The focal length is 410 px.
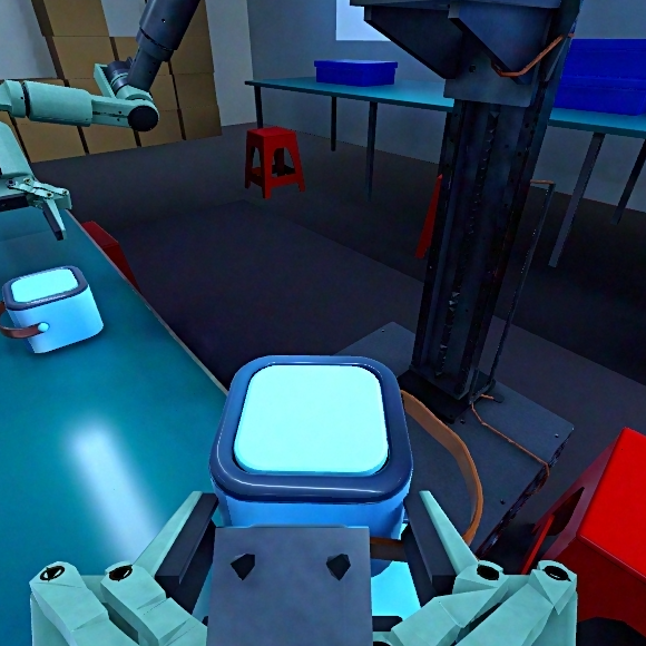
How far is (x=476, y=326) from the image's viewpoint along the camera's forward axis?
795 mm

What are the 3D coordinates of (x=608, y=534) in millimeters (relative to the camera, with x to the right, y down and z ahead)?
(425, 314, 612)

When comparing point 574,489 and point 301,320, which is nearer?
point 574,489

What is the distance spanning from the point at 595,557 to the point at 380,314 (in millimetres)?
1356

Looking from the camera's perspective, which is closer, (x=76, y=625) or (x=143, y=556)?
(x=76, y=625)

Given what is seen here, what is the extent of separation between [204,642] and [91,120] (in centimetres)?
88.5

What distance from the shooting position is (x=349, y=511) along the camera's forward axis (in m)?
0.16

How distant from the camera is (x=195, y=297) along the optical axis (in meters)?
2.02

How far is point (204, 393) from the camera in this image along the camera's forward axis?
1.458 ft

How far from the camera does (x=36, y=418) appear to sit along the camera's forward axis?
0.42 metres

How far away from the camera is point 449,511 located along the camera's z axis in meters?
0.74

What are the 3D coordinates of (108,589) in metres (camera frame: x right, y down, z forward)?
(-0.058, 0.072, 0.112)

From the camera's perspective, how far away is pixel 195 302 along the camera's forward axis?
1986 mm

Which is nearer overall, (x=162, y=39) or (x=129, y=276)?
(x=162, y=39)

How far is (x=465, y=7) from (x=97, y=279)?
2.011 feet

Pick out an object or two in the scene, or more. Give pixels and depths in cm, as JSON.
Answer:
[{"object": "blue box", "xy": [296, 426], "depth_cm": 18.3}]

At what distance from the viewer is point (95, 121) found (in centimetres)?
76.9

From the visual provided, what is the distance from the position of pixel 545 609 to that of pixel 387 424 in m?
0.09
